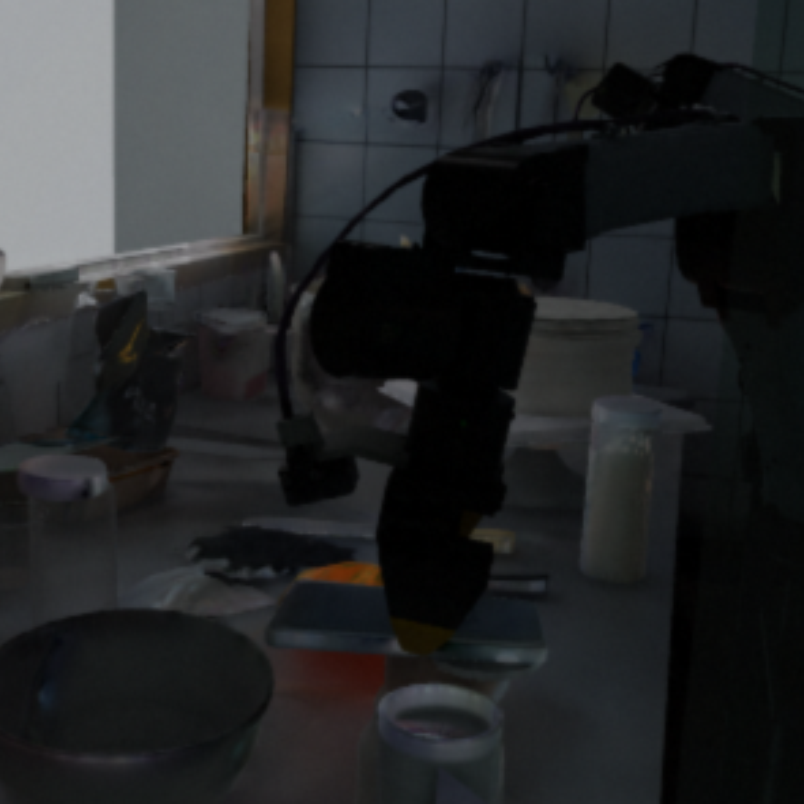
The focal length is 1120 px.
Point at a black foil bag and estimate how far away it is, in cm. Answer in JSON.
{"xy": [134, 374], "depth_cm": 124.8}
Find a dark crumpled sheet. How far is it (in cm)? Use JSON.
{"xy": [265, 560], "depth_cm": 110.2}
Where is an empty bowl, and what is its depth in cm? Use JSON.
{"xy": [113, 696], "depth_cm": 79.2}
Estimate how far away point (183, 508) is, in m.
1.296
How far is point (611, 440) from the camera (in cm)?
108.4
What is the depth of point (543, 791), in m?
0.745
